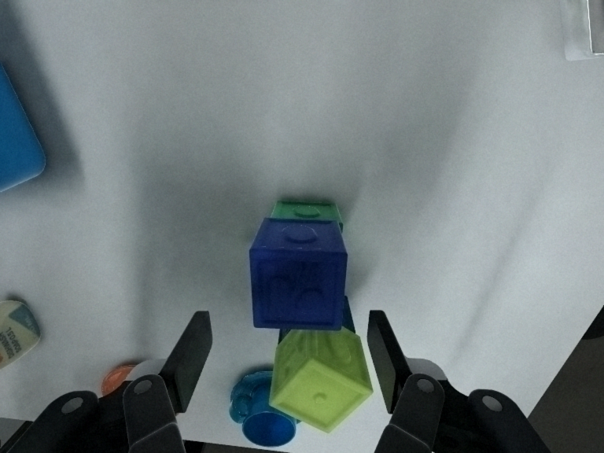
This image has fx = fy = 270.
(1) The blue cup near x=267, y=421 or the blue block near x=301, y=281, farther from camera?
Solution: blue cup
(2) The light green block near x=336, y=361 or the point at x=300, y=237, farther from camera?
Solution: light green block near x=336, y=361
(3) The point at x=177, y=222 or the point at x=347, y=348, farther from camera?
Solution: point at x=177, y=222
(4) Guess how far the point at x=50, y=28 is from the lens. Answer in m. Just the number.
Solution: 0.203
(5) What's the camera's distance to the point at x=77, y=51? Answer in m. Just the number.
Solution: 0.208
(6) What distance is the point at x=392, y=37 from the camera at? Answer in m. Just the number.
Solution: 0.201
(7) What's the range from the camera to the point at x=403, y=150? Answer in m. Just the number.
Solution: 0.230
(8) Work out how far the blue block near x=301, y=281 is from the light green block near x=336, y=361. Answer in m. Just the number.
Solution: 0.077
